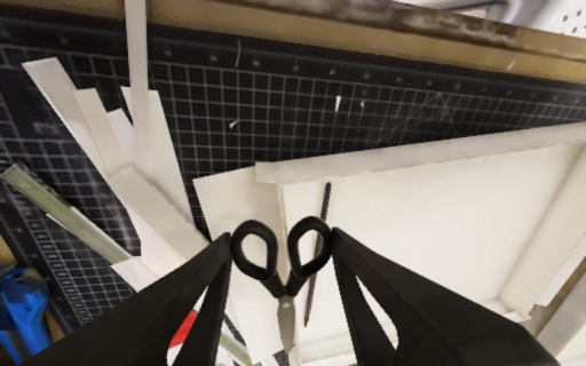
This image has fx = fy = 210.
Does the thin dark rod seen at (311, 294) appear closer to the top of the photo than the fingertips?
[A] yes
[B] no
B

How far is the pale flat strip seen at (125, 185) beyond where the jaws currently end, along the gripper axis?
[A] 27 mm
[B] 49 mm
B

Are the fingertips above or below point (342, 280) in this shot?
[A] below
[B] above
B

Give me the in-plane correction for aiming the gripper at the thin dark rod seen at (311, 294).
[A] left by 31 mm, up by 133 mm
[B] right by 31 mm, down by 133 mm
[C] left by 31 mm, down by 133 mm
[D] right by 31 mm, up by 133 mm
B

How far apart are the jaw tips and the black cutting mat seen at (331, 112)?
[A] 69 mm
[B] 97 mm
B

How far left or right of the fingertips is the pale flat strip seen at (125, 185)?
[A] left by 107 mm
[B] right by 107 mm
A

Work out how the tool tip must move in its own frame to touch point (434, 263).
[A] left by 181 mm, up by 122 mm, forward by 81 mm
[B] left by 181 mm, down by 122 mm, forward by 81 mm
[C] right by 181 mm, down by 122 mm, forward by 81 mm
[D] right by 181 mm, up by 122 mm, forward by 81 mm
C

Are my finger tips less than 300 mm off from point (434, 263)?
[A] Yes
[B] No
A

